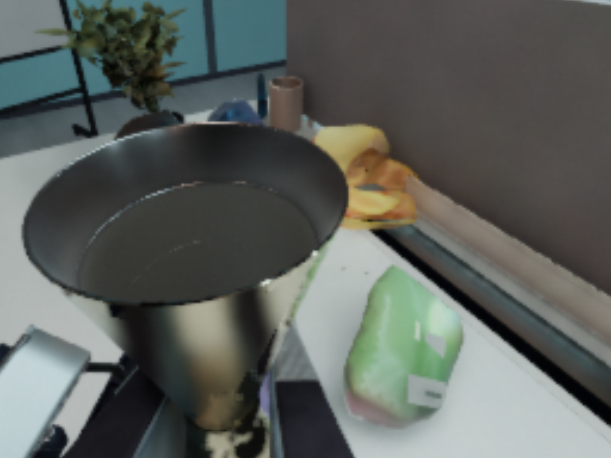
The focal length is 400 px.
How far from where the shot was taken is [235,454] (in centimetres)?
9.0

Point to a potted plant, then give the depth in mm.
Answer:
[142,77], 611 mm

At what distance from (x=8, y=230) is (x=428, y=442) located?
1.987 ft

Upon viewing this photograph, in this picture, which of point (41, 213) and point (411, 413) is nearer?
point (41, 213)

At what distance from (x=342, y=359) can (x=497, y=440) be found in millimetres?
151

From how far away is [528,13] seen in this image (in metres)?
0.421

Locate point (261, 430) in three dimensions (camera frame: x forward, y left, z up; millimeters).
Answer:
(96, 10, -39)

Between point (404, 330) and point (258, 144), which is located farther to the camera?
point (404, 330)

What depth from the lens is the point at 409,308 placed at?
0.442 meters

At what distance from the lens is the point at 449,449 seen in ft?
1.356

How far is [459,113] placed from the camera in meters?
0.554

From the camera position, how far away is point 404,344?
42.2 centimetres

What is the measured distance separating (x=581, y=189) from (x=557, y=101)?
4.17 inches

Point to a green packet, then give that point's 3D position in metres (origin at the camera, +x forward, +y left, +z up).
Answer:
(399, 342), at (0.422, -0.088, -0.095)

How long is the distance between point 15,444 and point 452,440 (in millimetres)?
383

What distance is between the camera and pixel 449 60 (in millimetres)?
527

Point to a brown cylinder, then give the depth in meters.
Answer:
(280, 110), 0.818 meters

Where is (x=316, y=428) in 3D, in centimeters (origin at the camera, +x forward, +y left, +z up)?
(7.5, -0.1, -3.0)

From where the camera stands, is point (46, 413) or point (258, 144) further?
point (46, 413)

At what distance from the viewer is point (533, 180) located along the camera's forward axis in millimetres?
514
